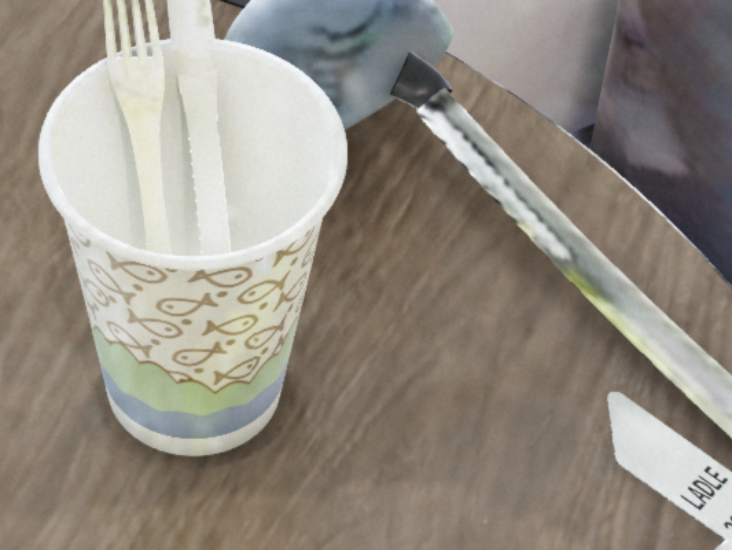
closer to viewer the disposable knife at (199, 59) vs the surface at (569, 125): The disposable knife at (199, 59).
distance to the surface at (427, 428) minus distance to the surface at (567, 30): -923 millimeters.
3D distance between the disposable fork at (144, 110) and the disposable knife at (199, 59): 23 millimeters.
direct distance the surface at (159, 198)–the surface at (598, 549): 174 millimeters.
